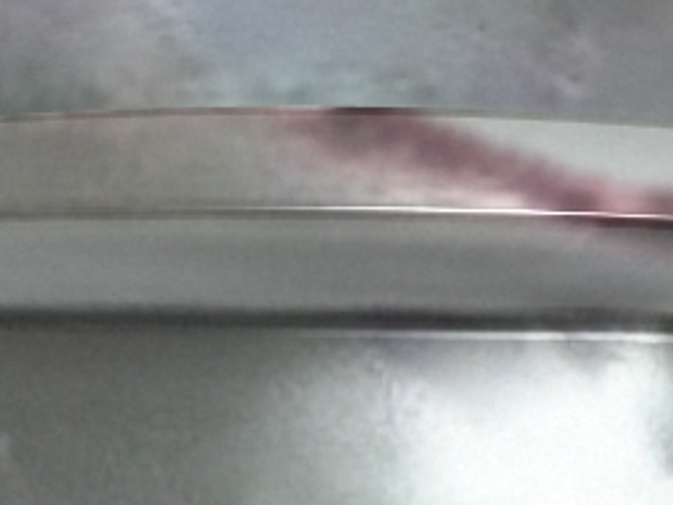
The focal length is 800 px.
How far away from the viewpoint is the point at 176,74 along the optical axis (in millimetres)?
108

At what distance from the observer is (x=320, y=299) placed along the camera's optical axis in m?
0.097

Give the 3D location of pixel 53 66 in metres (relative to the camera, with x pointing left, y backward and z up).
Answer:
(0.040, -0.108, 0.027)

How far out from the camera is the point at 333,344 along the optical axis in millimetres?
102

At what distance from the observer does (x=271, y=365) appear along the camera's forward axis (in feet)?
0.333

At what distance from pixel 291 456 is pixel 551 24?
6.9 centimetres

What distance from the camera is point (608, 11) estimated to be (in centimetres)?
10.8

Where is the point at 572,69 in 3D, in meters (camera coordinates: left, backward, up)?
(-0.033, -0.107, 0.026)

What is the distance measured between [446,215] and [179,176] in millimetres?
22

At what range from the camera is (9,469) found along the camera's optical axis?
101 millimetres

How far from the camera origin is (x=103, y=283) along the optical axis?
0.090 m

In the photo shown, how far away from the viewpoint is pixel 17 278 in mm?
88

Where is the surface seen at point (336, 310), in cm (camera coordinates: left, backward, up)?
(0.0, -10.1, -0.7)

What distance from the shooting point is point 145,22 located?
0.109m
